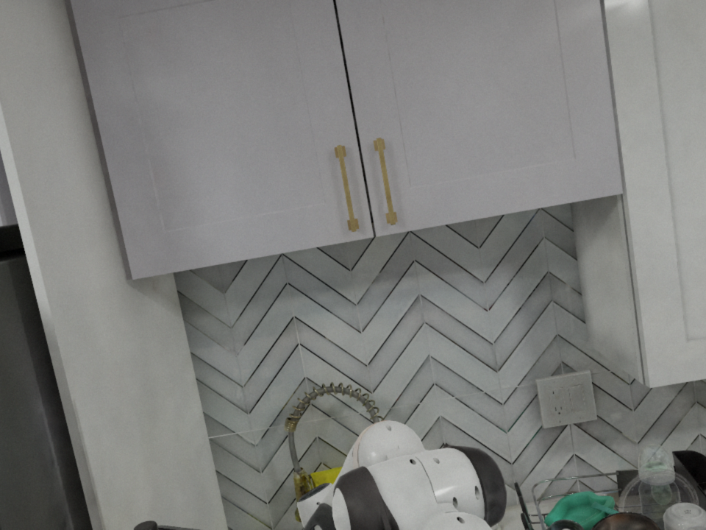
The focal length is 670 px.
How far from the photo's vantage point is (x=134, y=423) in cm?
116.6

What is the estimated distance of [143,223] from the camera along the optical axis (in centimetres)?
121.3

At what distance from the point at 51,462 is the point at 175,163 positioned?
0.535m

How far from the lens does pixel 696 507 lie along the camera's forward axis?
4.068ft

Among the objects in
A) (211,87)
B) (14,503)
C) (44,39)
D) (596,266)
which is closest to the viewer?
(14,503)

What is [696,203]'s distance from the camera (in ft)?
3.971

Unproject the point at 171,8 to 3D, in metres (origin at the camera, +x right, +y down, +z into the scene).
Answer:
(-0.315, -0.445, 1.165)

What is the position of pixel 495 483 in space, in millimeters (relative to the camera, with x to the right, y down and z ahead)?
(173, 266, 821)

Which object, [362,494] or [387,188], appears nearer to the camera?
[362,494]

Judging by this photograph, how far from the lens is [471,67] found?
3.869 feet

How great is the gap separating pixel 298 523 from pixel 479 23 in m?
1.197

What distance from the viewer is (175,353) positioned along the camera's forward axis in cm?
146.4

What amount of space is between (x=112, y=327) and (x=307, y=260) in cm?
51.9

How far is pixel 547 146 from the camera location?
3.931 feet

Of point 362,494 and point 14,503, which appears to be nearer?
point 362,494

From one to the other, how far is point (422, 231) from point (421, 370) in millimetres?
327

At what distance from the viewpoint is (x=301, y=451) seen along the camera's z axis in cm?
161.2
